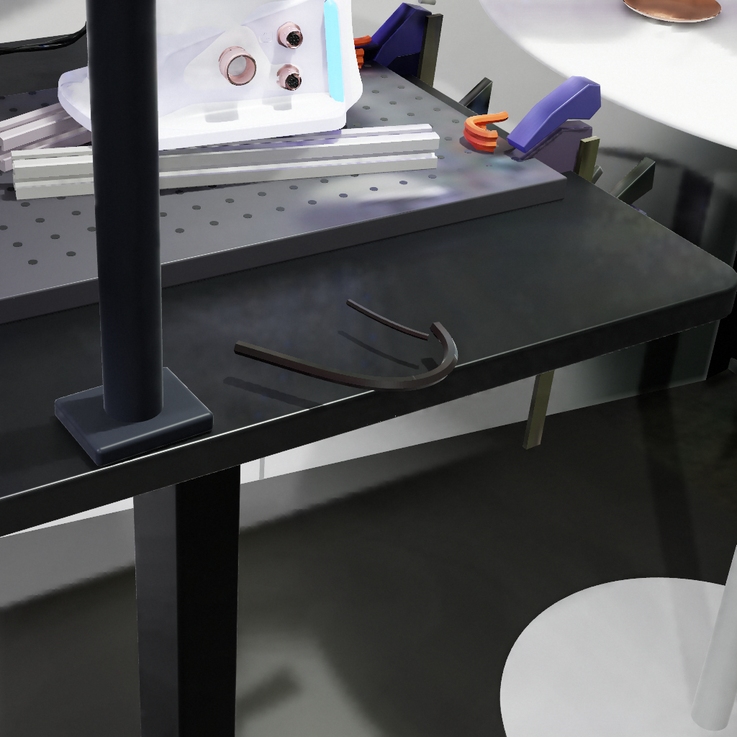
Say the depth of pixel (527,499). (Unit: m)
Answer:
2.45m.
Length of the straight line joining pixel (488,635) and pixel (532,614) (m)?
Answer:
0.09m.
Can you tell if pixel (92,552) is more than 4m away from the camera? Return a boolean.
Answer:
False
Could you tell me how far apart pixel (527,499) and pixel (351,628) really are (m)?
Answer:
0.46m.
